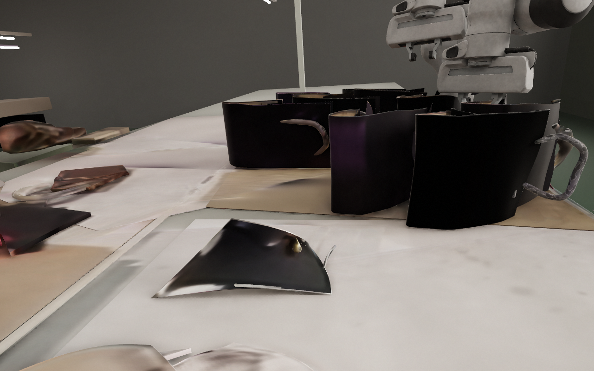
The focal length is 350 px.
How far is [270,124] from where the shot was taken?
3.708ft

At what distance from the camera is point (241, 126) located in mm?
1161

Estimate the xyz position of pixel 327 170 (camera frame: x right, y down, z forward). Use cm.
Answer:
(9.8, -4.6, 111.9)

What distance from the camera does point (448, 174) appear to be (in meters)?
0.650

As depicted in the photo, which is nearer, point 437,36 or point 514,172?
point 514,172

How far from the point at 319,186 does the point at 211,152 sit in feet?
2.184

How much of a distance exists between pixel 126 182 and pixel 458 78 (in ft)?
3.334

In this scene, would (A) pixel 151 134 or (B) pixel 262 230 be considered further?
(A) pixel 151 134

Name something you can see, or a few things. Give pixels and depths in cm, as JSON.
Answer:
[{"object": "black tote bag", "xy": [301, 126], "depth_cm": 111.1}, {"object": "brown cardboard sheet", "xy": [315, 196], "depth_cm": 91.1}, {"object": "black flap panel", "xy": [236, 259], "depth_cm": 55.1}]

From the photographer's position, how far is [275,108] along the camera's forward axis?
110.8 cm

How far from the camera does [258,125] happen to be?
1143 millimetres

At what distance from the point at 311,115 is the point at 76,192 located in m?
0.746

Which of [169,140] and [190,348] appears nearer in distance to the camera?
[190,348]

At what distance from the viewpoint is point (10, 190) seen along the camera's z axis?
1.147m

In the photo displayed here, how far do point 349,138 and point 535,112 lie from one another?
33.6cm

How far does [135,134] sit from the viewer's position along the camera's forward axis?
2060 mm

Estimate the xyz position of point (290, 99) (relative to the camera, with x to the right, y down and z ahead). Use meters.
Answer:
(-0.024, -0.331, 1.357)

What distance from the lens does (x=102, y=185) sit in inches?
44.56
